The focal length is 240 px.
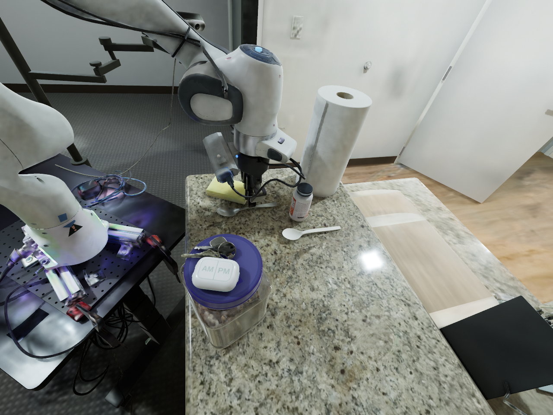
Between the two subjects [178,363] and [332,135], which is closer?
[332,135]

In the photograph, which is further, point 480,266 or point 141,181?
point 141,181

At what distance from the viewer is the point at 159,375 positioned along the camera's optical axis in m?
1.155

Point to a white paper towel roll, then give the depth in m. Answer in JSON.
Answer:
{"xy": [330, 113], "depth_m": 0.547}

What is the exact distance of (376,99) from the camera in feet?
6.723

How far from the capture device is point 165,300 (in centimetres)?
139.8

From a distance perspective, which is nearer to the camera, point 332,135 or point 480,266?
point 332,135

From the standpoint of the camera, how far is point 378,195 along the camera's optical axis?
899mm

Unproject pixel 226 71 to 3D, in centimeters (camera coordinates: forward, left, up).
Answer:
(37.3, 8.0, 21.6)

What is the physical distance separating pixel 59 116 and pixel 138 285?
48.8 cm

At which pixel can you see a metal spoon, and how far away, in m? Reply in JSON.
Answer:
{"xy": [233, 211], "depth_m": 0.645}

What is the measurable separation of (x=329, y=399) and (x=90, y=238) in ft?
2.298

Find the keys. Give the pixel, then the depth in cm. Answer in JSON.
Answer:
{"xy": [221, 248], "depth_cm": 35.2}

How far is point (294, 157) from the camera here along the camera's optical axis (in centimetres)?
229.2

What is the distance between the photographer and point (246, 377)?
1.308 ft

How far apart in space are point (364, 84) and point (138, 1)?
1940 mm

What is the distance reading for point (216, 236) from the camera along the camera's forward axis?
1.245 ft

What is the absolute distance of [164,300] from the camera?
55.03 inches

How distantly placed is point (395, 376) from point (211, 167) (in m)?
2.158

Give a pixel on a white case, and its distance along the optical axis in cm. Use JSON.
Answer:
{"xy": [214, 267], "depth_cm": 31.8}

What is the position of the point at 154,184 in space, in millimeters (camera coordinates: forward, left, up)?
(2049, 1062, 201)
